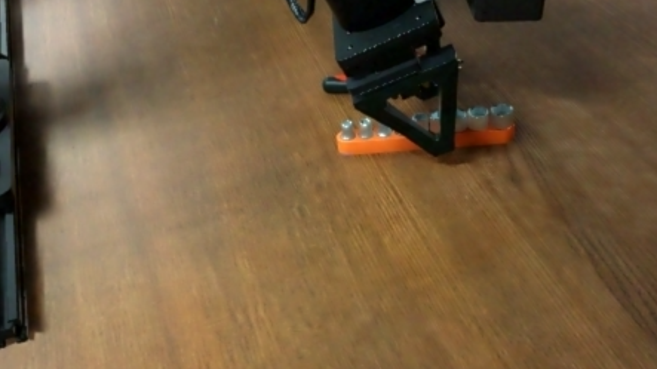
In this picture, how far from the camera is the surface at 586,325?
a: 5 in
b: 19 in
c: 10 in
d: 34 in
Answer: b
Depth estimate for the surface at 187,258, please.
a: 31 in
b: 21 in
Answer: b
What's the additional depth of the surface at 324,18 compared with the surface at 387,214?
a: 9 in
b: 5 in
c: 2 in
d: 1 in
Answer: a
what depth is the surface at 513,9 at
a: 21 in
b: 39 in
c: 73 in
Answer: a
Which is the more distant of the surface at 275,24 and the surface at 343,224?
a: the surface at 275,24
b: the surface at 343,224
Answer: a
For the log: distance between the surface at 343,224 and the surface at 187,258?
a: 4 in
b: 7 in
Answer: a
